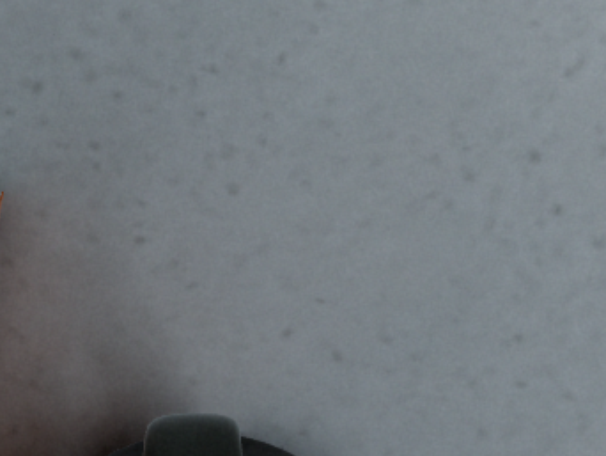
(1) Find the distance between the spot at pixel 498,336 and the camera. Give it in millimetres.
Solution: Around 224 mm.
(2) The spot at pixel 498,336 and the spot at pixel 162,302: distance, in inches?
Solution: approx 2.7 in
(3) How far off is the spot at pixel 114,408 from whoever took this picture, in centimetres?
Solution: Its depth is about 22.7 cm.
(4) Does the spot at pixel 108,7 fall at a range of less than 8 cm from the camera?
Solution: Nope.
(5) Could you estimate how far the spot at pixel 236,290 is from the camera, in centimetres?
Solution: Looks like 21.5 cm.
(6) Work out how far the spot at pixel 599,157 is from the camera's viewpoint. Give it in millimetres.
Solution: It's about 206 mm away.
